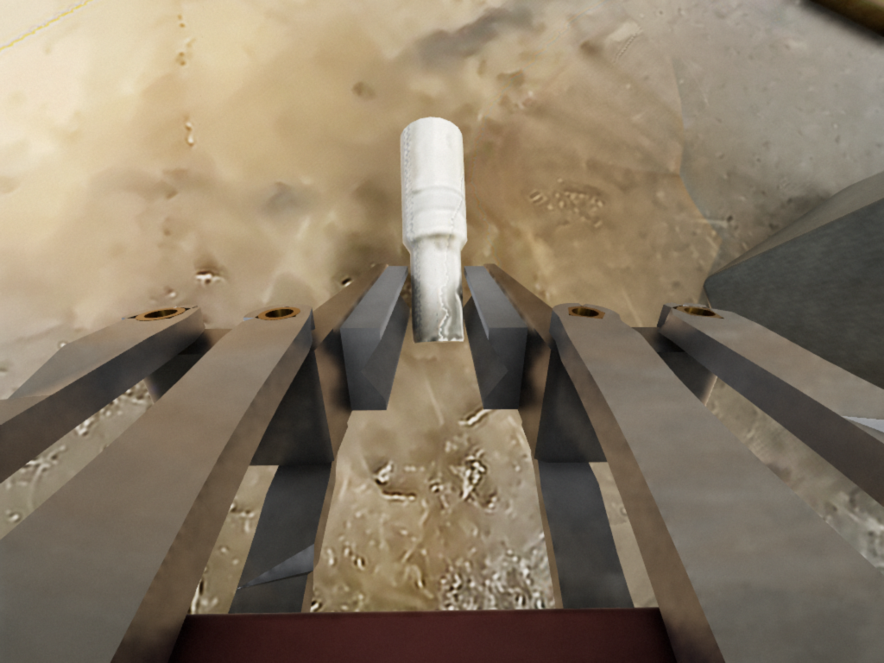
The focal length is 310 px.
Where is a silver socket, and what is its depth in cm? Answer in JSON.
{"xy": [437, 255], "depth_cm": 10.0}
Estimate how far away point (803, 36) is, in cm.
16.0
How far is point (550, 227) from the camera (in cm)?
15.3
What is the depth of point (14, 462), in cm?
2.5
